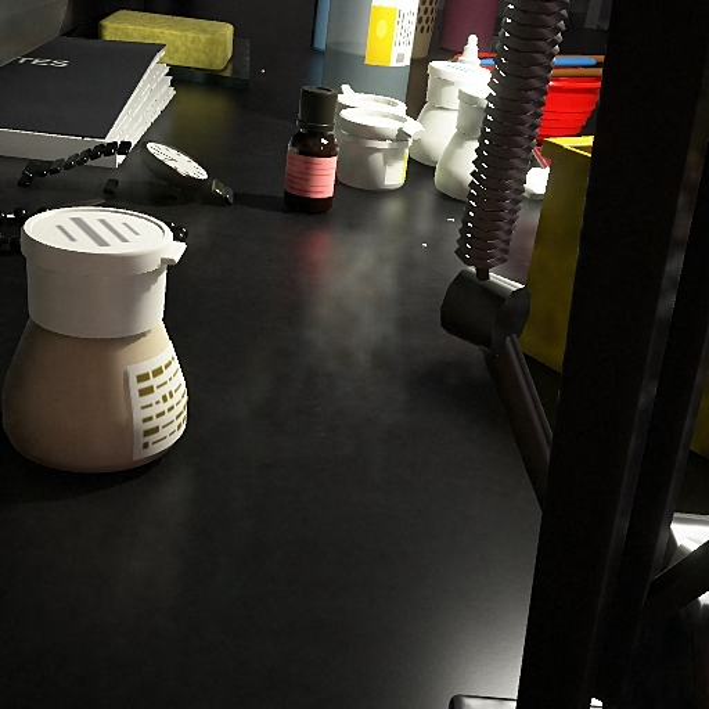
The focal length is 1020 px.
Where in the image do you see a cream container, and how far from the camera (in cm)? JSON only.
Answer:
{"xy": [69, 406], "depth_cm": 26.1}

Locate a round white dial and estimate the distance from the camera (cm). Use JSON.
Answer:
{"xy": [189, 172], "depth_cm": 49.5}

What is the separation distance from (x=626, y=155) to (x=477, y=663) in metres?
0.15

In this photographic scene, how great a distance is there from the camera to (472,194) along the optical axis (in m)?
0.14

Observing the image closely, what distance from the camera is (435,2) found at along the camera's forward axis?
1.02 m

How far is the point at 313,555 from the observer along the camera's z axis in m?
0.25

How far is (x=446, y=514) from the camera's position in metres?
0.28

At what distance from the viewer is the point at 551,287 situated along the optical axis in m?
0.36

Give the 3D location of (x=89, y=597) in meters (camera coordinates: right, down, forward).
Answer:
(-0.059, 0.054, 0.227)

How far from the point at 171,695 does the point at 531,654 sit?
3.46 inches

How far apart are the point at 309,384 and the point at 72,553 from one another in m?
0.12

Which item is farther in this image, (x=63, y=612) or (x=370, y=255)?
(x=370, y=255)

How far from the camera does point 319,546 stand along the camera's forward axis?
255mm

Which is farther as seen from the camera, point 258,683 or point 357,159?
point 357,159

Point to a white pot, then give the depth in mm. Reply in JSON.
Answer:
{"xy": [389, 169], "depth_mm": 559}

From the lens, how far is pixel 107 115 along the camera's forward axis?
565 millimetres

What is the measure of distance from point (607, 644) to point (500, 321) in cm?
5.7

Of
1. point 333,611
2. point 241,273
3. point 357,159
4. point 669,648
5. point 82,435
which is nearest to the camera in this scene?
point 669,648

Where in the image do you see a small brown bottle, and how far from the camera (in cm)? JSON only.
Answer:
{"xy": [309, 166], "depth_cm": 49.6}

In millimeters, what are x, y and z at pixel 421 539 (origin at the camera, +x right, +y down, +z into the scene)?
(17, 48, 263)

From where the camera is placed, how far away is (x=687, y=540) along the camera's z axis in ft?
0.58
